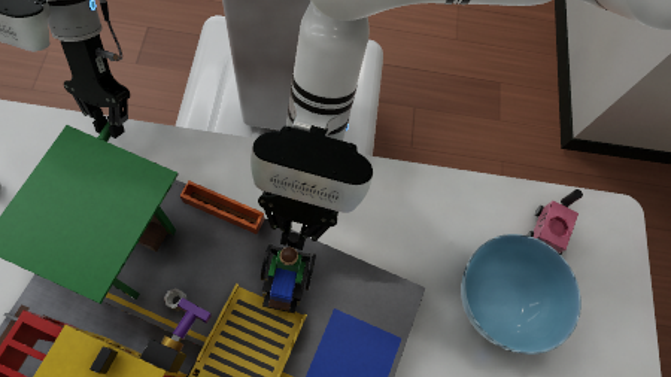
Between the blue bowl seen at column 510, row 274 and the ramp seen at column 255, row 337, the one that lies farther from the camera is the blue bowl.
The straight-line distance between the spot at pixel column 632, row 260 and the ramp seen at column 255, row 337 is 55.4 cm.
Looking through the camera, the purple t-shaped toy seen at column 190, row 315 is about 53.8 cm away.
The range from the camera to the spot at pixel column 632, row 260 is 74.8 cm.
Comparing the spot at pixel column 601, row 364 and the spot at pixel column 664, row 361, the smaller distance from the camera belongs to the spot at pixel column 601, row 364.
